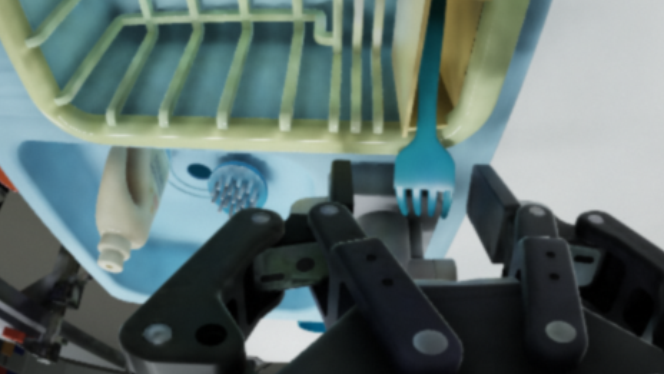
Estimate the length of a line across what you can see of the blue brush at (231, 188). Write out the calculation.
Real size ≈ 3.6 cm
Opposite edges: (210, 195), (264, 178)
Size in pixels = √((264 − 210)² + (195 − 178)²) = 57 px
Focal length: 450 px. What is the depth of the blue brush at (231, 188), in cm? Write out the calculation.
Distance = focal length × real size / size in pixels = 450 × 3.6 / 57 = 28.4 cm
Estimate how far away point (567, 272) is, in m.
0.085
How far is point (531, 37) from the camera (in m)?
0.140
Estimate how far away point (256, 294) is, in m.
0.117
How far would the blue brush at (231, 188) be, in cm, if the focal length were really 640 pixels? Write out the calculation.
Distance = focal length × real size / size in pixels = 640 × 3.6 / 57 = 40.4 cm
